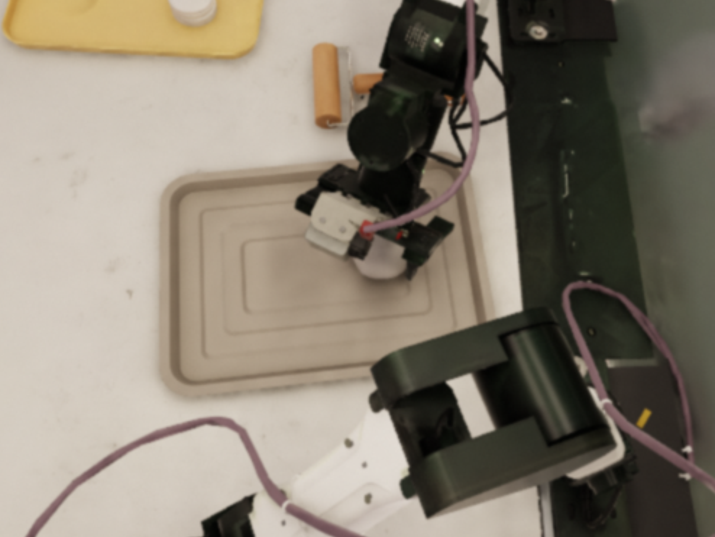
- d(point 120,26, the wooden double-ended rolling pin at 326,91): 286 millimeters.
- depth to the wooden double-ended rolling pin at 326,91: 1030 millimeters.
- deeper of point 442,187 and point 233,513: Point 442,187.
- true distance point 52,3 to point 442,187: 551 millimeters.
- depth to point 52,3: 1127 millimeters.
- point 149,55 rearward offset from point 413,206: 293 millimeters.
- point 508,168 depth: 1016 millimeters.
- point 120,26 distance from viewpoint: 1110 millimeters.
